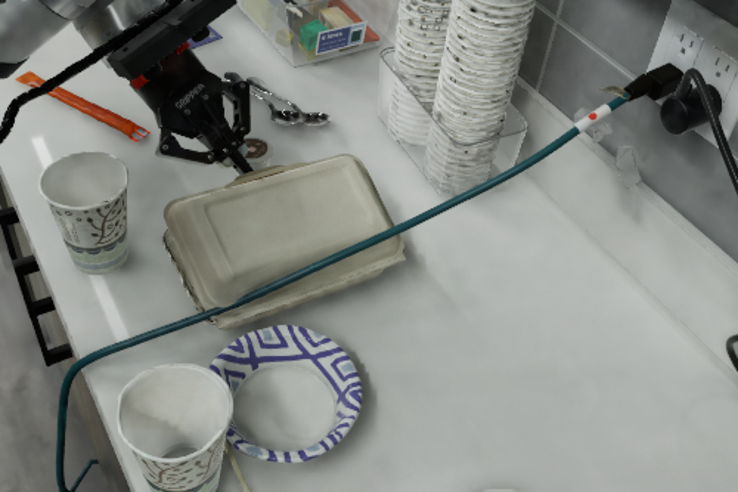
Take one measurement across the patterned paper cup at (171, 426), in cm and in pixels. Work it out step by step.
Real size ≈ 8.4 cm
Endpoints: (116, 426), (226, 426)
Size in the image = 226 - 116 = 110 px
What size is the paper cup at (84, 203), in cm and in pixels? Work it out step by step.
Real size ≈ 13.1 cm
Endpoints: (84, 152), (84, 272)
Size in the image = 272 - 152 = 120 px
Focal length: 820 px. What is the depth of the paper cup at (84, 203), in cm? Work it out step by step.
Depth = focal length · real size / size in the image = 820 · 13.1 / 120 = 89.5 cm
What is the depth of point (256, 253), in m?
0.820
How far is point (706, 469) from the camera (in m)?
0.788
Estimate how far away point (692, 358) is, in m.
0.885
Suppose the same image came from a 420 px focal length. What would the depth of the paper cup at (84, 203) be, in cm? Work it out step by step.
Depth = focal length · real size / size in the image = 420 · 13.1 / 120 = 45.9 cm
